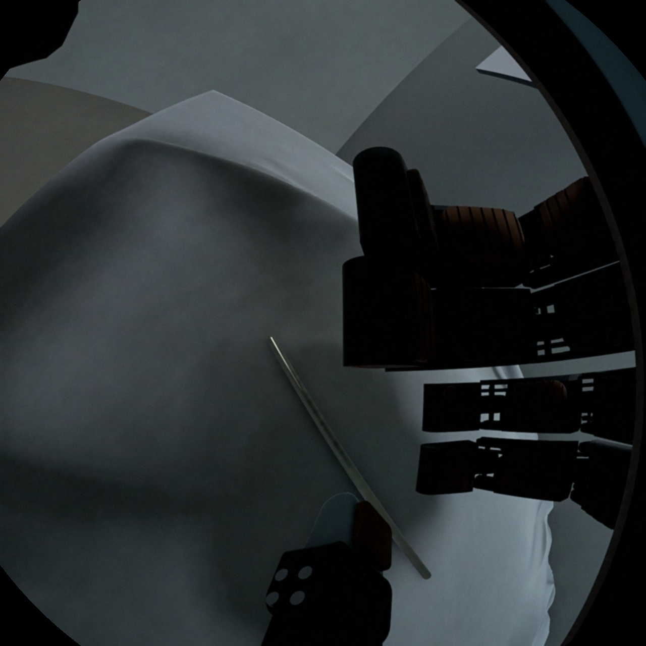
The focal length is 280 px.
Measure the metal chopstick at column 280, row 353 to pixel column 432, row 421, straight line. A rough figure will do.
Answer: 0.08 meters
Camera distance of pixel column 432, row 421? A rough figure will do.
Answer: 0.10 meters
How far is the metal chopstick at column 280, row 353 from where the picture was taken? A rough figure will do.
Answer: 0.14 meters
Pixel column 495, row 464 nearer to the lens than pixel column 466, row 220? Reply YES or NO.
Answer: NO
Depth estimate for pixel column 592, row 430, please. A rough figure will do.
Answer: 0.06 meters
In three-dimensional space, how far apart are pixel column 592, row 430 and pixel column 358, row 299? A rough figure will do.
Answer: 0.09 meters
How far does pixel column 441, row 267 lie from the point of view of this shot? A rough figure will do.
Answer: 0.07 meters
